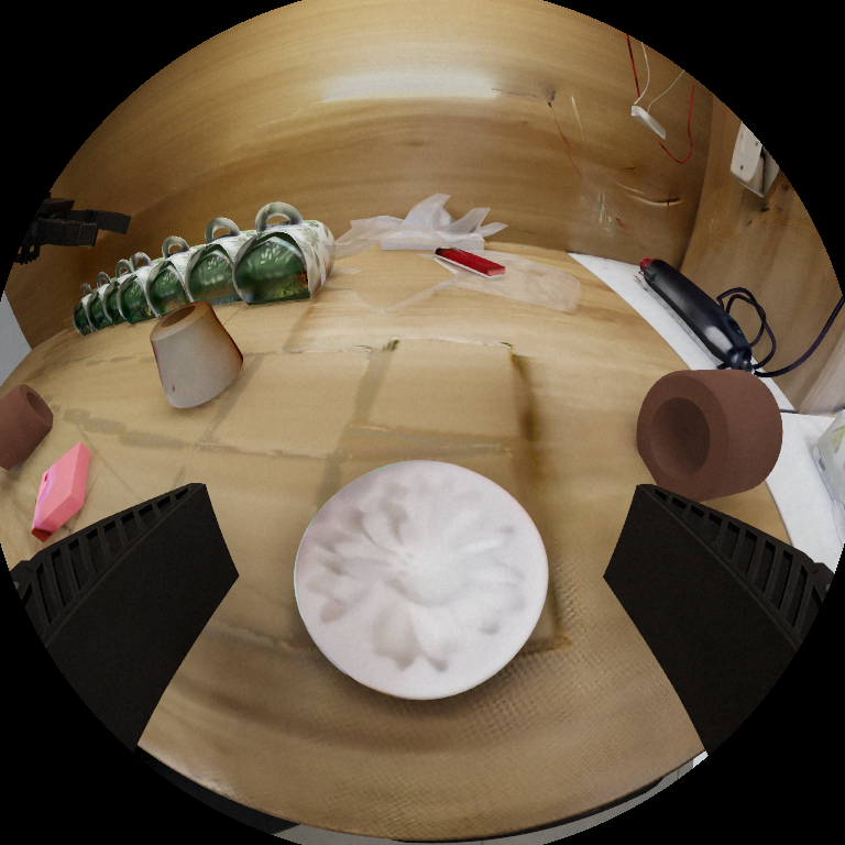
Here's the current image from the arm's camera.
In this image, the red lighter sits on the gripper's right.
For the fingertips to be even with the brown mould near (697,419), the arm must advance 23 mm.
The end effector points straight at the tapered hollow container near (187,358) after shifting 114 mm left and 38 mm up.
